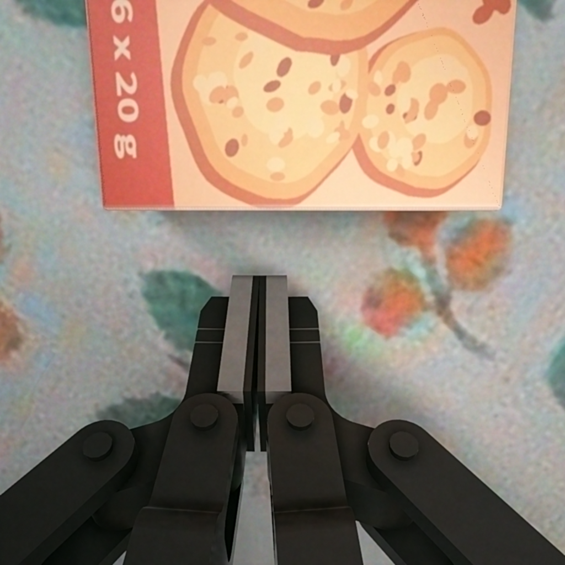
Between the point at (32, 307) and the point at (326, 59), my fingertips are closest to the point at (326, 59).
The point at (249, 136) is located two inches from the end effector's fingertips.
